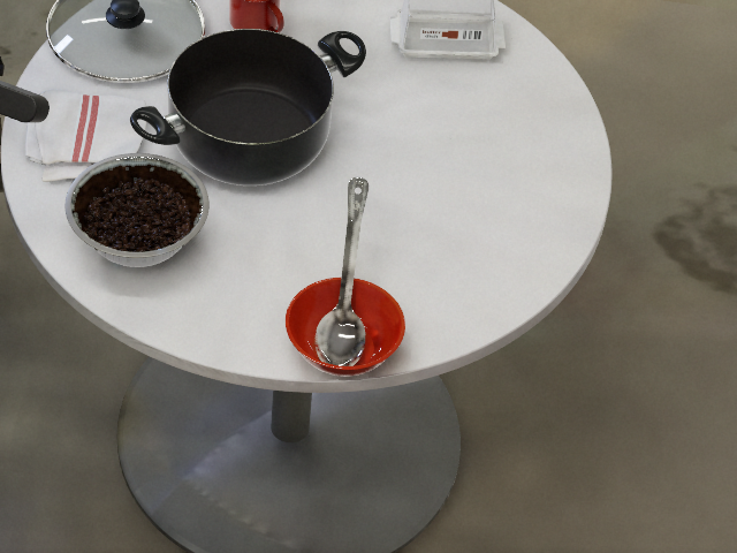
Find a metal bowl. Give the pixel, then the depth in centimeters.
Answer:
(109,171), 300.2 centimeters

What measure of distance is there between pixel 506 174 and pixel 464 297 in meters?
0.26

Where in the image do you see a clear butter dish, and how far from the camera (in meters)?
[397,40], 3.290 meters

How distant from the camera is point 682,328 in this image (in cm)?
393.6

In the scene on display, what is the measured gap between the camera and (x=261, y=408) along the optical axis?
3709 millimetres

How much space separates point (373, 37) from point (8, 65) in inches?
47.56

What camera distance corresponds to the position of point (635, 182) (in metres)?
4.18

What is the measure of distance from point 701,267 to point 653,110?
0.43 m

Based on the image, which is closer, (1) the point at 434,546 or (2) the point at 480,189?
(2) the point at 480,189

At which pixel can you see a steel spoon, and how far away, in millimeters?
(332,342), 2889 millimeters

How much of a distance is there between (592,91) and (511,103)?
1134 mm

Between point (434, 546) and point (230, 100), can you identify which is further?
point (434, 546)

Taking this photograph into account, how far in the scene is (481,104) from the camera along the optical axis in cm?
323.8

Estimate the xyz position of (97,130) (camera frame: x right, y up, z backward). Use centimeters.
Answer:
(-40.3, 21.7, -313.0)

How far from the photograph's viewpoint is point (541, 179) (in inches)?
123.61

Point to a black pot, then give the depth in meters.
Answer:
[244,77], 3.218 meters

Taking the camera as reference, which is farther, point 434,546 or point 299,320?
point 434,546

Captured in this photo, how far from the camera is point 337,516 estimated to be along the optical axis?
11.727 feet

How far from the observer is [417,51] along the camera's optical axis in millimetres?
3277

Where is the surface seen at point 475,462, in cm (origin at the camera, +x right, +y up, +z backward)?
(18.7, -32.7, -369.8)

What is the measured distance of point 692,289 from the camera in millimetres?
4003
